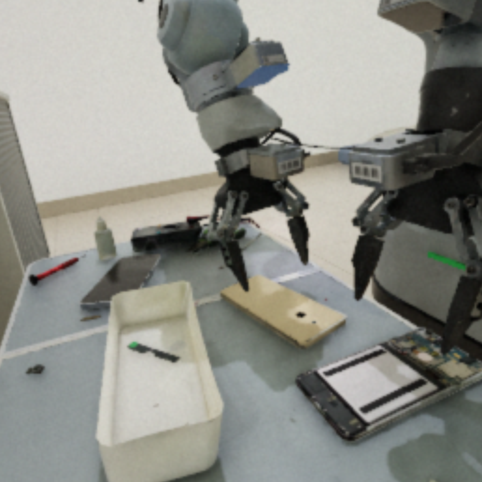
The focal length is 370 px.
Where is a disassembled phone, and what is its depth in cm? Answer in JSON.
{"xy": [380, 370], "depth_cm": 31.9}
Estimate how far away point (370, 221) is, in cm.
31.8
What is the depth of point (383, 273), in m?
0.764
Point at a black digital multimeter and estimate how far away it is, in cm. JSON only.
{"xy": [167, 232], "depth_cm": 65.9}
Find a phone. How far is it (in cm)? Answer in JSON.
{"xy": [124, 279], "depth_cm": 53.6}
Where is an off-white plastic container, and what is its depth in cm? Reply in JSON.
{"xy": [124, 423], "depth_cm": 29.8}
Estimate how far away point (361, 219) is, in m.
0.335
